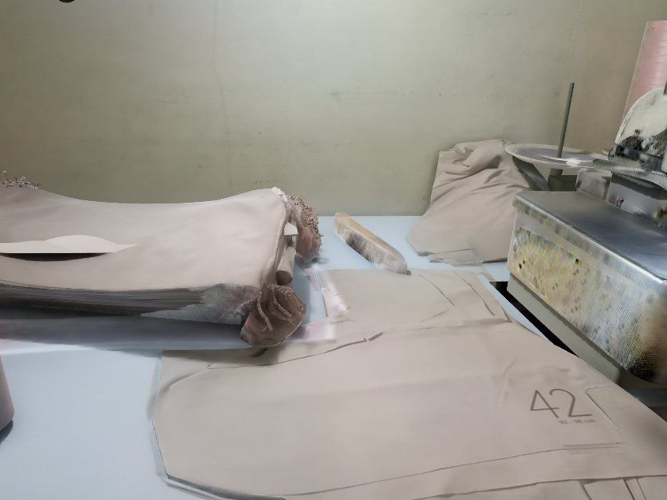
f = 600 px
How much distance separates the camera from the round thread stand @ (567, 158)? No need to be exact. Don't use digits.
seventy-six centimetres
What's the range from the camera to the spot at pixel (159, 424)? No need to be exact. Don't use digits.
thirty-seven centimetres
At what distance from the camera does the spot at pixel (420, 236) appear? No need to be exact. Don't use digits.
seventy-three centimetres
